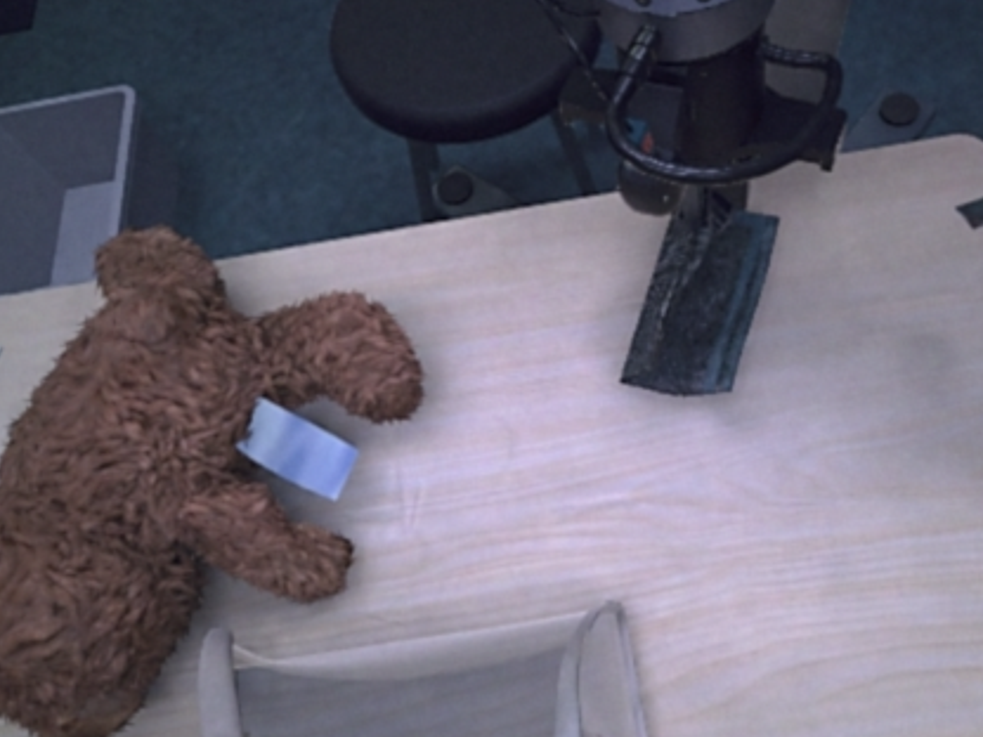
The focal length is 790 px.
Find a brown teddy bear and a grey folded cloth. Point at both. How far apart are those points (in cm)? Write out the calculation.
Brown teddy bear: pixel (88, 561), depth ~ 41.7 cm
Grey folded cloth: pixel (679, 315), depth ~ 54.5 cm
Gap across the image ~ 35.7 cm
Depth gap = 54.5 - 41.7 = 12.8 cm
Total distance = sqrt(gap across the image**2 + depth gap**2) = sqrt(35.7**2 + 12.8**2) = 37.9 cm
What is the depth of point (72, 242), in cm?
143.0
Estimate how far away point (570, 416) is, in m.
0.533
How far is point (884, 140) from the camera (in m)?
1.160
